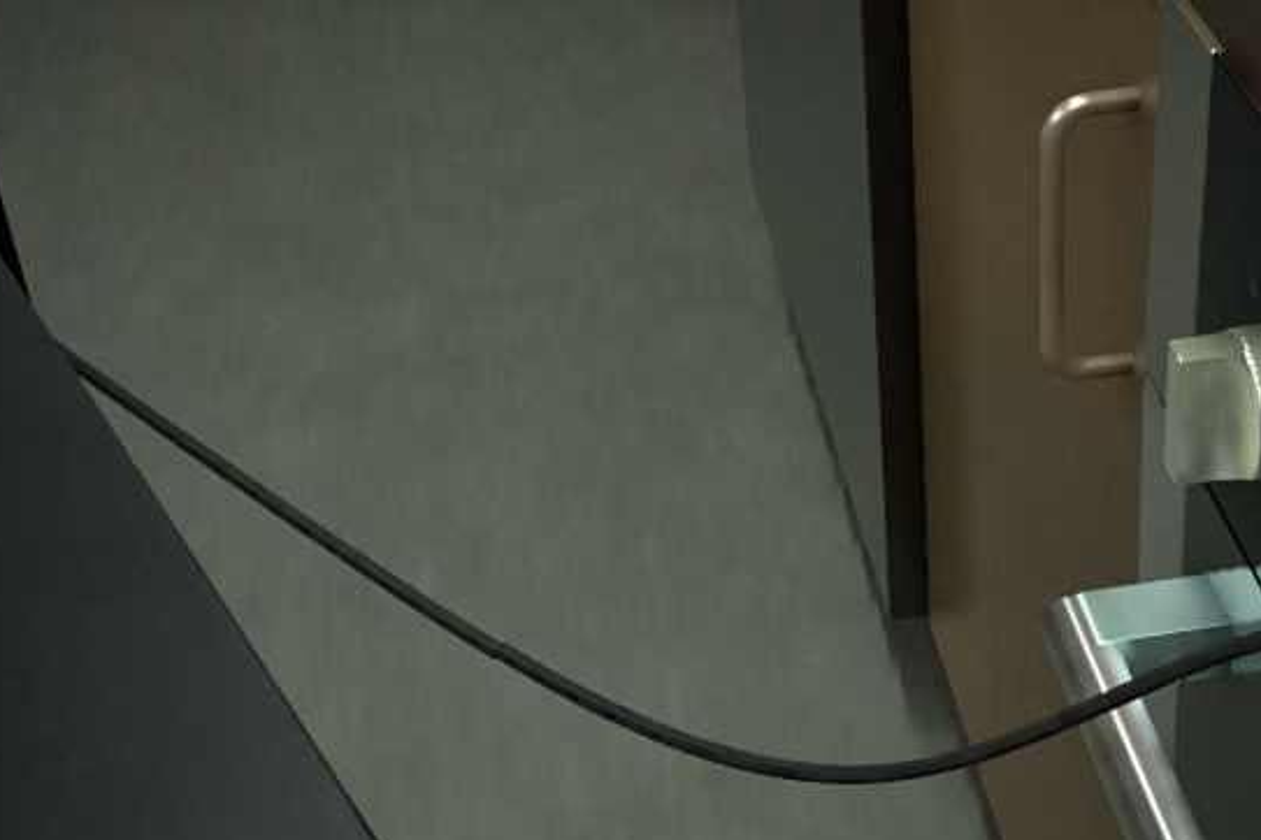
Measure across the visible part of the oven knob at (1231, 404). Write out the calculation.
Physical size ≈ 3.7 cm
Edges: (1227, 329), (1237, 480)
Apparent size = √((1237 - 1227)² + (480 - 329)²) = 151 px
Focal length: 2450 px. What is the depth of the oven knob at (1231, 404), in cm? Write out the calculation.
Distance from the camera = focal length × physical size / apparent size = 2450 × 3.7 / 151 = 60.0 cm
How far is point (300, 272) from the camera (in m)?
2.10
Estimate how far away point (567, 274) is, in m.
2.07
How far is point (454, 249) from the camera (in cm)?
211.8
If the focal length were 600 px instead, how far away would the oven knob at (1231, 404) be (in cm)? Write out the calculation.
Distance from the camera = focal length × physical size / apparent size = 600 × 3.7 / 151 = 14.7 cm
